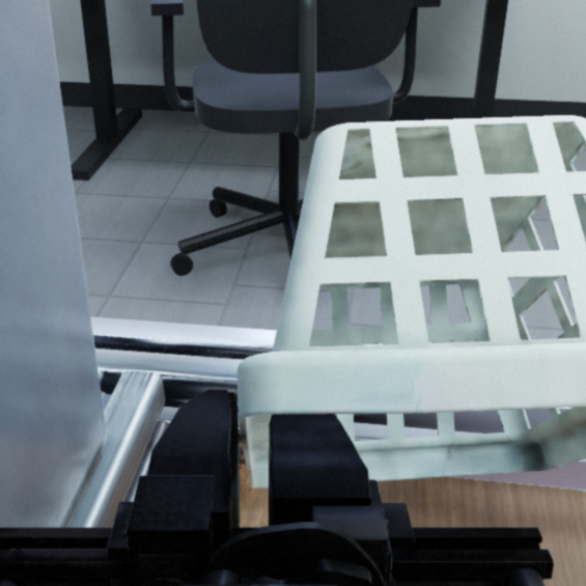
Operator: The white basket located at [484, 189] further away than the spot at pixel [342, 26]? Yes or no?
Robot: No
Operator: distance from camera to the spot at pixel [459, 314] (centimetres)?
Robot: Approx. 208.6 centimetres
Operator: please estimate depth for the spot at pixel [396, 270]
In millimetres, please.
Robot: Approx. 161 millimetres
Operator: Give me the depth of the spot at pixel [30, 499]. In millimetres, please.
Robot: Approx. 223 millimetres
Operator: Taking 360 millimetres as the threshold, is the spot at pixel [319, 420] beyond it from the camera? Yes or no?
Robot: No
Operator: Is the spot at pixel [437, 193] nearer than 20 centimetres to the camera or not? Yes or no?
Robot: Yes
